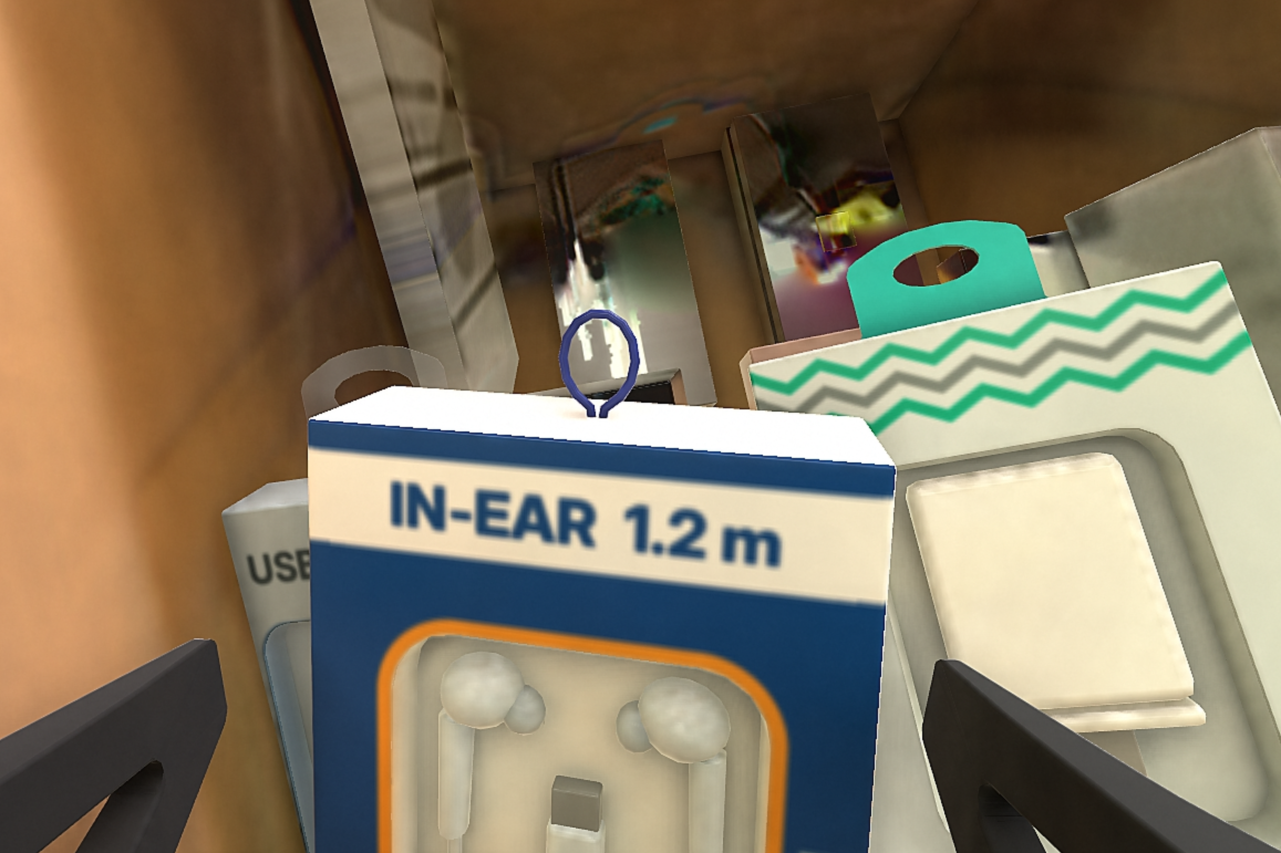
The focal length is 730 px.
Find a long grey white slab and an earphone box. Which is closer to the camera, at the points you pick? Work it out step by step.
Long grey white slab: pixel (416, 189), depth ~ 21.2 cm
Earphone box: pixel (737, 642), depth ~ 10.5 cm
Depths: 10.5 < 21.2
Closer: earphone box
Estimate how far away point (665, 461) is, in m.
0.104
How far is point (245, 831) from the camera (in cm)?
14.0
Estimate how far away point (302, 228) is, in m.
0.230
